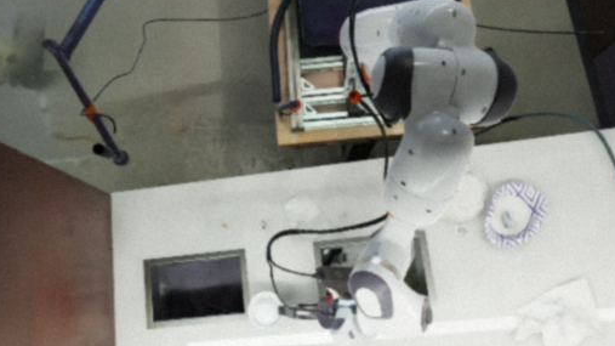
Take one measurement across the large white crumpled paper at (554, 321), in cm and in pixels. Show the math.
Real span ≈ 22.0 cm
Edge pixels: (508, 338), (595, 307)
Span in pixels = √((595 − 508)² + (338 − 307)²) = 92 px
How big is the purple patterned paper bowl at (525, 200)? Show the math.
Real span ≈ 16.5 cm
Edge pixels: (505, 246), (526, 184)
Span in pixels = √((526 − 505)² + (246 − 184)²) = 65 px
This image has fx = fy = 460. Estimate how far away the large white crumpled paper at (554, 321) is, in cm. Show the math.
Distance from the camera = focal length × real span / span in pixels = 460 × 22.0 / 92 = 110.0 cm
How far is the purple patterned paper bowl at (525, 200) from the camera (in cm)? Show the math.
Distance from the camera = focal length × real span / span in pixels = 460 × 16.5 / 65 = 116.8 cm
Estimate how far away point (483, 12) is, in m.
2.173
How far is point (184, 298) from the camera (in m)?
1.605
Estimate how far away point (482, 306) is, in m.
1.136
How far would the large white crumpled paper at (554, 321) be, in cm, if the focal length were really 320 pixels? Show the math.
Distance from the camera = focal length × real span / span in pixels = 320 × 22.0 / 92 = 76.5 cm
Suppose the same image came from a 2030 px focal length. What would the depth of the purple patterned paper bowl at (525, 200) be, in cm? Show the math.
Distance from the camera = focal length × real span / span in pixels = 2030 × 16.5 / 65 = 515.3 cm
